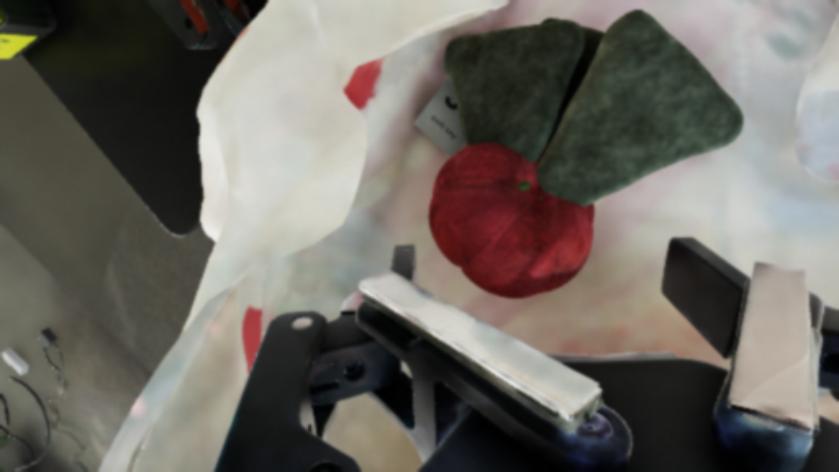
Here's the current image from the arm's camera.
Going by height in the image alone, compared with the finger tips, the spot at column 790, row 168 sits higher.
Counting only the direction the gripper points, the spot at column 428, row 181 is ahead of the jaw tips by 3.8 in.
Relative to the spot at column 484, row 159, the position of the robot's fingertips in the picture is lower.
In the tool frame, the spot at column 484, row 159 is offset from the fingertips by 0.6 in to the left, 1.1 in up and 1.4 in forward.
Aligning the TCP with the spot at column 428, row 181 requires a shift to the left.
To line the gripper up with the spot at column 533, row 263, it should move 0.1 in to the right and 0.3 in down.
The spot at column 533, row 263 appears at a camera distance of 7.1 in.
